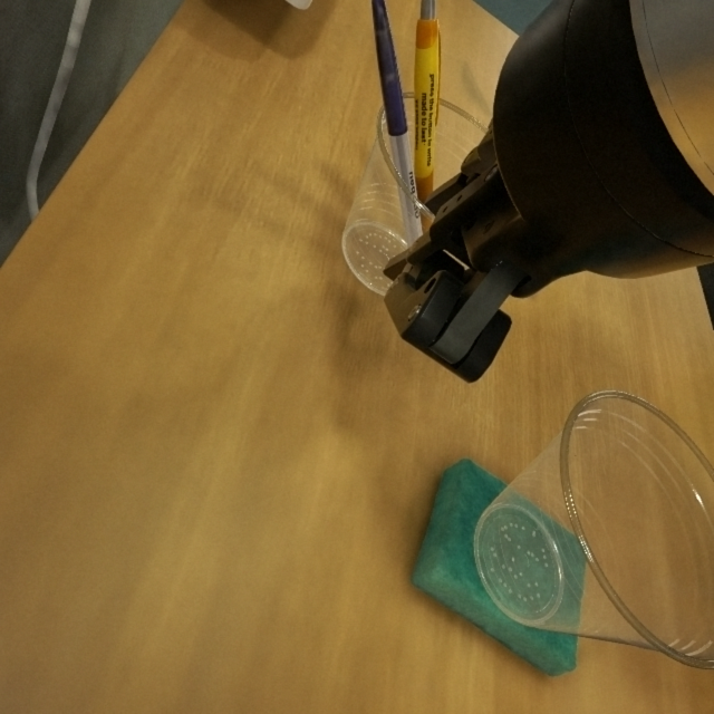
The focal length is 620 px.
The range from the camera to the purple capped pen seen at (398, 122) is 28 cm.
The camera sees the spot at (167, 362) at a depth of 25 cm.
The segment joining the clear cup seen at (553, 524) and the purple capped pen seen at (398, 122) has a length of 18 cm.
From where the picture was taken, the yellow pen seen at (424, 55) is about 28 cm away.
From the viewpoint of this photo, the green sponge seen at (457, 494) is 27 cm away.
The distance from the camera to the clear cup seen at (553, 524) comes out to 21 cm.
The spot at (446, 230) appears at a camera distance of 21 cm.
